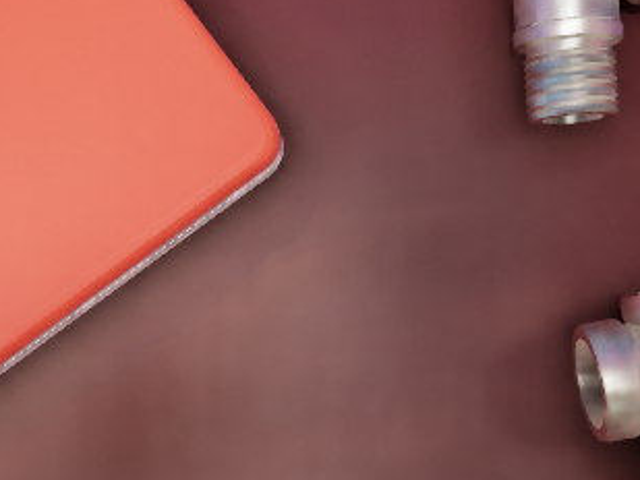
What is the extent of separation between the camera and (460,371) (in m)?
0.256

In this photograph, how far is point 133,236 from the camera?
23.7cm

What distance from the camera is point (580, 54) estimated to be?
0.242 meters

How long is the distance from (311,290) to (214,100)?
0.048 metres

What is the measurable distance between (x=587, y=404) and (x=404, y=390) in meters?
0.039

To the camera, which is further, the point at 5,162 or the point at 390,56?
the point at 390,56

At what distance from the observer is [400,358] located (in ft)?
0.840

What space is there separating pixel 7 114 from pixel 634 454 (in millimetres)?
153

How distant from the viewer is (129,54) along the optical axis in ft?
0.791

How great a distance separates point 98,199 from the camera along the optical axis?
23.8cm

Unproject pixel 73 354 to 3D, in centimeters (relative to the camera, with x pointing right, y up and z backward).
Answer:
(-5.4, -2.5, -25.6)

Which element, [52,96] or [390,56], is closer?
[52,96]

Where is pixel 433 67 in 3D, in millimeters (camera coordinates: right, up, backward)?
(26, 39, -262)

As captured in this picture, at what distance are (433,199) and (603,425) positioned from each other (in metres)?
0.062

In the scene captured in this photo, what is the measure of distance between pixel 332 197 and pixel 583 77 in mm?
60

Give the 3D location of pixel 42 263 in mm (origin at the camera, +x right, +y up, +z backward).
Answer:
(-56, -5, -237)

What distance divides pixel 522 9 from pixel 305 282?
7.5 cm

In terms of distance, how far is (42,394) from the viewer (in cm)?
25.6

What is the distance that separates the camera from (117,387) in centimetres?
25.6

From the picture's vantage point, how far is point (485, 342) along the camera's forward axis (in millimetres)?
256
